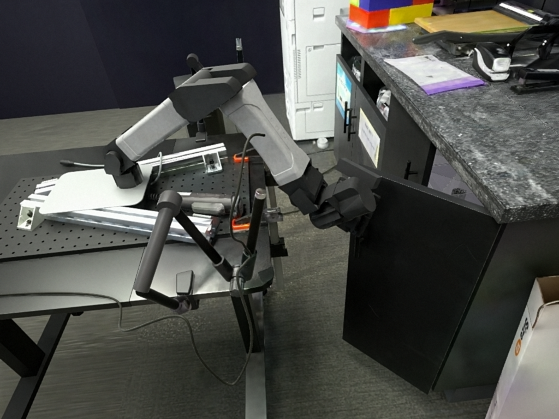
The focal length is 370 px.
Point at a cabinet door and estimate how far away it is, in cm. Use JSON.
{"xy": [420, 312], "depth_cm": 94.8}
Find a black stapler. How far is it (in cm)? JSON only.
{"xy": [536, 79], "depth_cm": 95.4}
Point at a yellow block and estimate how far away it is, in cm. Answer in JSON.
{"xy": [415, 11], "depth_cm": 151.9}
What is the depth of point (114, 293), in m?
0.681
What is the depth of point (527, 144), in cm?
78.1
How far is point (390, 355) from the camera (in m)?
1.150
